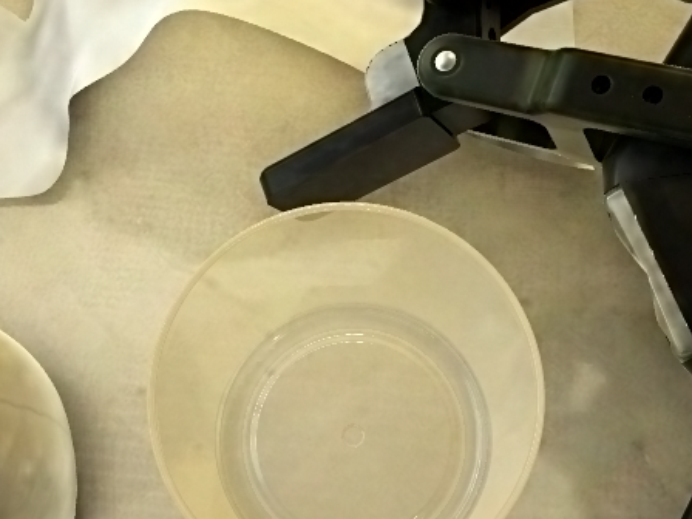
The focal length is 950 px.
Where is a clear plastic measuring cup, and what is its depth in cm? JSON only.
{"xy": [352, 444], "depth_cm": 20.9}
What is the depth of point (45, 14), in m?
0.24
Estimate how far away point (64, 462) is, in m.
0.19
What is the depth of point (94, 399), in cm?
21.8
